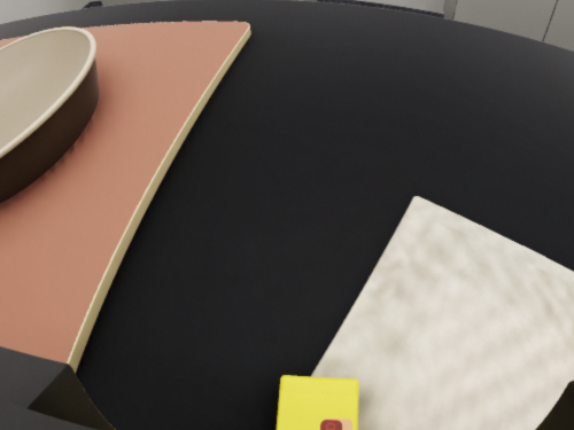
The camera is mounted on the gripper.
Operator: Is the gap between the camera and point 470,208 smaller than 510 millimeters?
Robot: Yes
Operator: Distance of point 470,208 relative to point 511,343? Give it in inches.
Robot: Approximately 3.5 inches
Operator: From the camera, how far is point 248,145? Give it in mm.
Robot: Approximately 269 millimeters
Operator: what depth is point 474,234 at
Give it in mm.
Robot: Approximately 212 millimeters
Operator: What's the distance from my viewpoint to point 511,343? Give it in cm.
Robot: Approximately 17.2 centimeters
